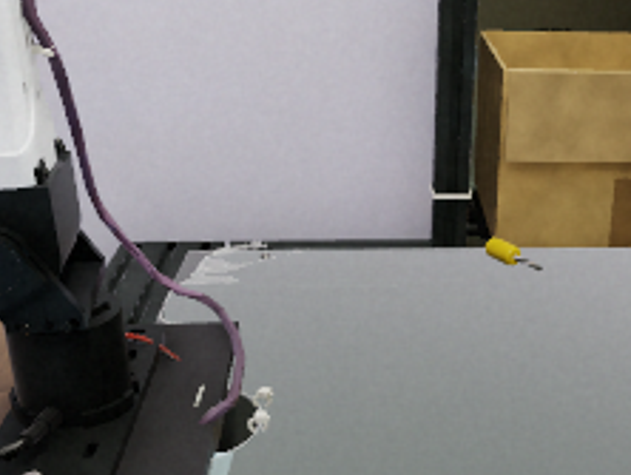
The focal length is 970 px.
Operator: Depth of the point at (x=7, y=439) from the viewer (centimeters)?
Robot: 54.9
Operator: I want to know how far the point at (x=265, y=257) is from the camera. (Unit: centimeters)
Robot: 83.8
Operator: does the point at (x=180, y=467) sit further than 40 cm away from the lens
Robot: Yep
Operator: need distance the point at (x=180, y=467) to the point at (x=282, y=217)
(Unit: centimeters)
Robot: 38.4
